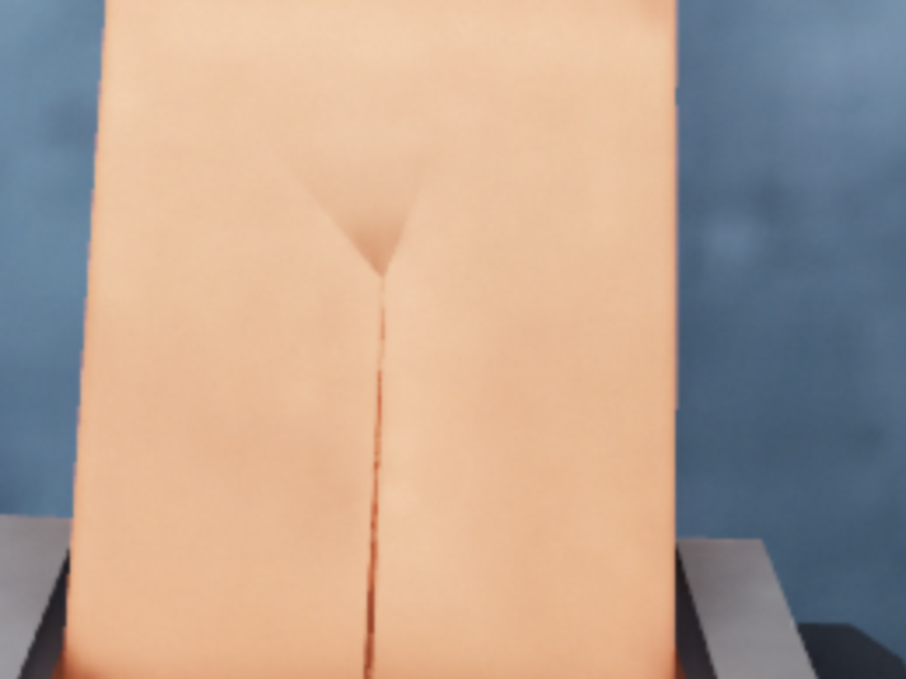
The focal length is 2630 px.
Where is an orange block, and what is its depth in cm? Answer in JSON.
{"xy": [288, 463], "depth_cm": 13.5}
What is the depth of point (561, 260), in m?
0.138
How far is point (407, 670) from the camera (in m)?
0.133
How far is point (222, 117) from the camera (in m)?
0.141
